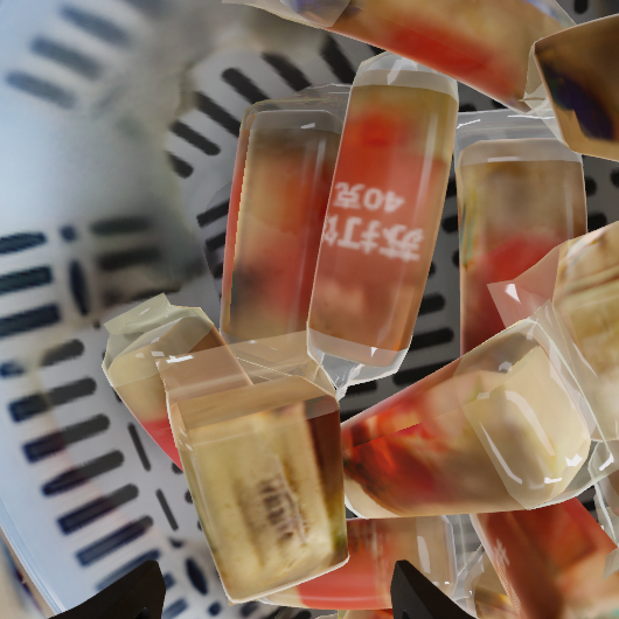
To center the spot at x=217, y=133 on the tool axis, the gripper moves 2.4 centimetres to the left and 13.4 centimetres up.
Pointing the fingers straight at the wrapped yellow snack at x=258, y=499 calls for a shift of 0.4 centimetres to the left and 2.3 centimetres up.
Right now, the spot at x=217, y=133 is 15.1 centimetres from the gripper tips.
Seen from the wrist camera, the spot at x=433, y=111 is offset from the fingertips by 4.1 centimetres to the right.
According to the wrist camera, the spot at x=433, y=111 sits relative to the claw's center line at 12.6 centimetres up.
